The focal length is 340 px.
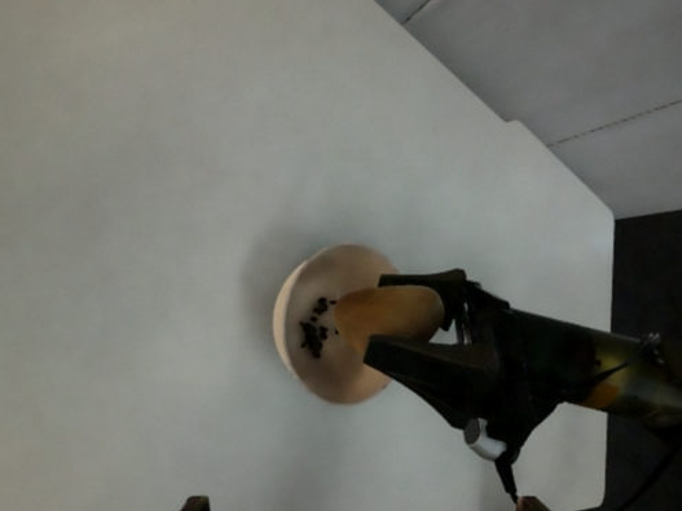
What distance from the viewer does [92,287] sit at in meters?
0.257

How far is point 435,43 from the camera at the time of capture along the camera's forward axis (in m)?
0.555

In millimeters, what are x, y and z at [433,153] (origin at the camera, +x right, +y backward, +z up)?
(134, -516, 147)

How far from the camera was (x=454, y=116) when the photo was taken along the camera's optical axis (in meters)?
0.555

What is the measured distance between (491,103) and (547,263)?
0.323 metres

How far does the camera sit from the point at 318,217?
15.19 inches

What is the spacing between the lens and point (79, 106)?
267mm

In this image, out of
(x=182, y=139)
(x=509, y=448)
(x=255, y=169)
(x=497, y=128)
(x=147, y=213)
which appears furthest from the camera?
(x=497, y=128)

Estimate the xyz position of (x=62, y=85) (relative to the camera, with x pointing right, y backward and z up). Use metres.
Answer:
(-0.212, -0.262, 0.128)

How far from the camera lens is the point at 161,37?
30.9cm

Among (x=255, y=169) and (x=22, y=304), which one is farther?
(x=255, y=169)

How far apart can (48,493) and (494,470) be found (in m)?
0.567

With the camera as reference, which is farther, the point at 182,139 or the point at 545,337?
the point at 182,139

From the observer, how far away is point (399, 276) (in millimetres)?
300

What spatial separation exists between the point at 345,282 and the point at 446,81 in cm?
37.5

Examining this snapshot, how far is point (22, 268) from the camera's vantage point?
235 mm

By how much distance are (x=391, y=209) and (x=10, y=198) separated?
36.8 cm

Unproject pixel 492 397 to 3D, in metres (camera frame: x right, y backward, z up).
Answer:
(0.085, -0.193, -0.081)

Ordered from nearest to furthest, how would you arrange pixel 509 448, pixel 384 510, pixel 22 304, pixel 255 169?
pixel 22 304 → pixel 509 448 → pixel 255 169 → pixel 384 510

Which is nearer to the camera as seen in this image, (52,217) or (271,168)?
(52,217)

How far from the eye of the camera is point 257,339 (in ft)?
1.080

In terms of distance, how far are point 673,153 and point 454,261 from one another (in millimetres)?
527

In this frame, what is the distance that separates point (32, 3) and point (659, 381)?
1.666ft
